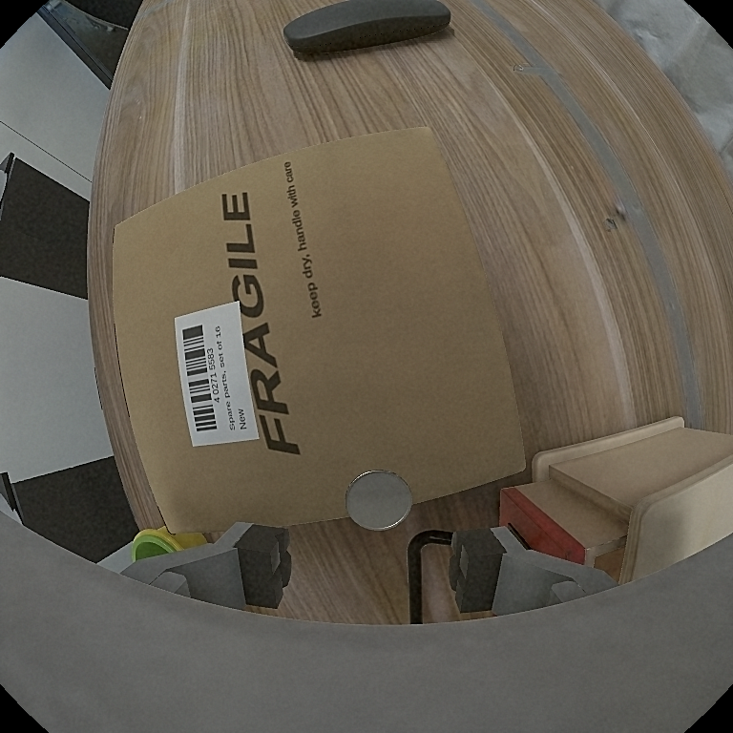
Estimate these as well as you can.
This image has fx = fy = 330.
Along the camera's viewing axis, the silver-grey disc seen at (368,502) is 4.4 in out.
Looking at the point at (646,361) and the cardboard box seen at (230,386), what sits nearer the lens is the cardboard box seen at (230,386).
The camera's distance to the dark grey glasses case seen at (339,31) comes out to 7.1 in.
